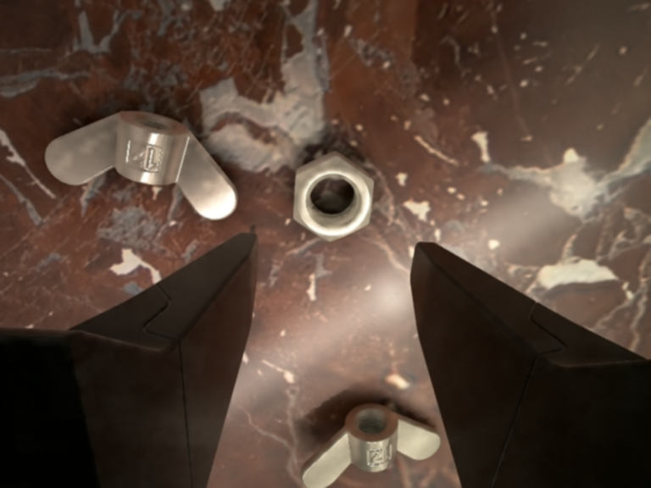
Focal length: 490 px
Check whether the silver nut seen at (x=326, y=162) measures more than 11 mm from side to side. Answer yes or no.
Yes.
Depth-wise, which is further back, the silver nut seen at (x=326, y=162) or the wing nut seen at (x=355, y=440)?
The wing nut, by depth.
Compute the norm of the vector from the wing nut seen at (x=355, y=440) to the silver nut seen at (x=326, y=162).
Estimated: 9.7 cm.
